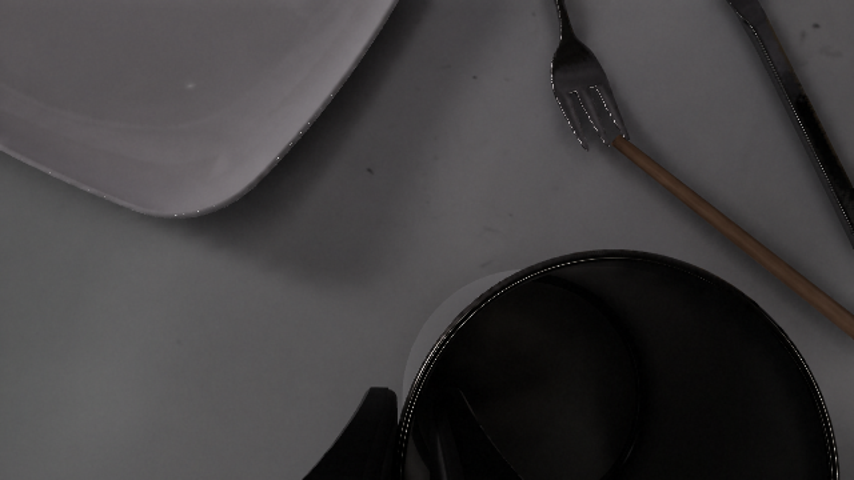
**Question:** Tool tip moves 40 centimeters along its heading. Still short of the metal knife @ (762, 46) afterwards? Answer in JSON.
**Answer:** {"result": false}

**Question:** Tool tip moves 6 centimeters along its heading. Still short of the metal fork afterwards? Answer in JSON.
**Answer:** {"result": true}

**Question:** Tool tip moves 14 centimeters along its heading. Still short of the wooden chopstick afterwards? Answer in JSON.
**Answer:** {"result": false}

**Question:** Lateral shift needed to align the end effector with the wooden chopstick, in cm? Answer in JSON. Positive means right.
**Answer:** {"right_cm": 15.9}

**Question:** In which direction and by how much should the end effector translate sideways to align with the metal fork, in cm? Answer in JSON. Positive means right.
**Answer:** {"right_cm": 7.0}

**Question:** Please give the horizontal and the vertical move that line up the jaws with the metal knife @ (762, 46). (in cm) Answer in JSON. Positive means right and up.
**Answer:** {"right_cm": 15.2, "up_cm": 8.8}

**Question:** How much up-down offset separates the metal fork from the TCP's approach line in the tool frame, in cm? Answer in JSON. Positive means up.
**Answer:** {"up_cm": 8.1}

